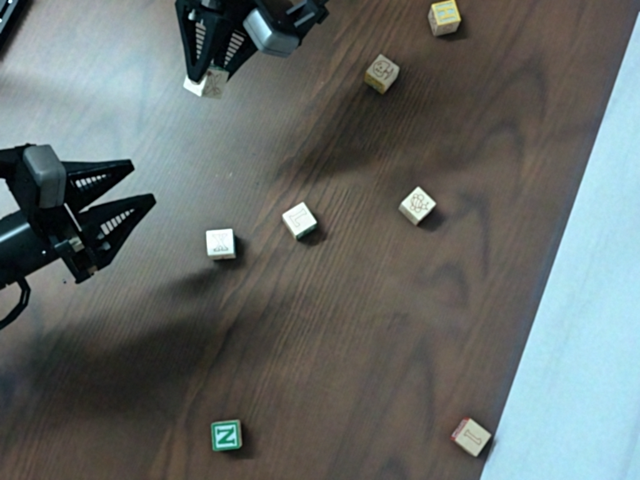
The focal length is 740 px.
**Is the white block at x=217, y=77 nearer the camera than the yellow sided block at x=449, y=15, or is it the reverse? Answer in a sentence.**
The white block is nearer the lens.

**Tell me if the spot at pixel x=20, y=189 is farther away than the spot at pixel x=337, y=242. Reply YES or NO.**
NO

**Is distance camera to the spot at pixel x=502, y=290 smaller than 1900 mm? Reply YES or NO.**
YES

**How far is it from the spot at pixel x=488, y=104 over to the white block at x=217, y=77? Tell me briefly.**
Just about 367 mm.

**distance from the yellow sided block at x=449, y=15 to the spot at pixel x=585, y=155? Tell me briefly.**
roughly 245 mm

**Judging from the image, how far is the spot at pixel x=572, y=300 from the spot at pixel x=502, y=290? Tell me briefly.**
Close to 128 mm.

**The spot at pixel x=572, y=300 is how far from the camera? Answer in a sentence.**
The depth is 769 mm.

